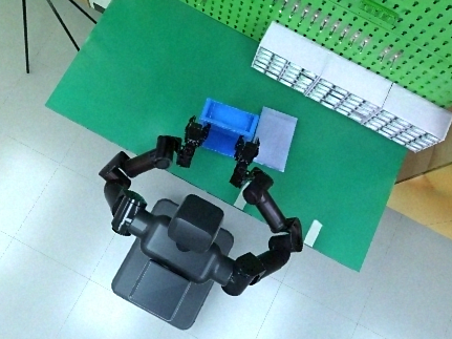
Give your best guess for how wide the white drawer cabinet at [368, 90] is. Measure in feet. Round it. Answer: 1 foot
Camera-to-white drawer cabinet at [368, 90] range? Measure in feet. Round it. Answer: 6 feet
